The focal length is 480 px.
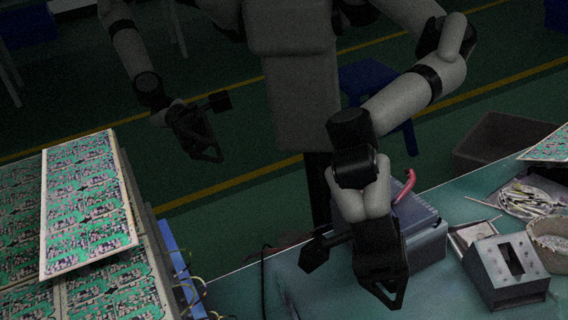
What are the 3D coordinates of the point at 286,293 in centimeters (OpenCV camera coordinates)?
(0.4, 22.8, 82.7)

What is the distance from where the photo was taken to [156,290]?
49.0 centimetres

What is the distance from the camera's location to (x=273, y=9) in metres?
1.012

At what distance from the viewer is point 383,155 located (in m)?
0.619

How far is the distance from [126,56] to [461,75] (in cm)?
69.6

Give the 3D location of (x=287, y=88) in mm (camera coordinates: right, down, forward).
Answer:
(7, -171, 1147)

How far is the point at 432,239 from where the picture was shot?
31.48 inches

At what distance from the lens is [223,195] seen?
2.411m

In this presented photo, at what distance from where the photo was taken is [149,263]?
52.4 cm

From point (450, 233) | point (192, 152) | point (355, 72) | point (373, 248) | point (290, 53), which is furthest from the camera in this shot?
point (355, 72)

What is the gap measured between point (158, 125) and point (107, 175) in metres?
0.414

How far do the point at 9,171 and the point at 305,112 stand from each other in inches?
25.93

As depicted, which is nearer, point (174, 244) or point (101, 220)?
point (101, 220)

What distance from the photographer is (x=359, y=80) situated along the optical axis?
2.236 m

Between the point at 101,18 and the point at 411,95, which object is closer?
the point at 411,95

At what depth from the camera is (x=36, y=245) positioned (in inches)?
22.75

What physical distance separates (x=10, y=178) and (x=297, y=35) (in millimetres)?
612
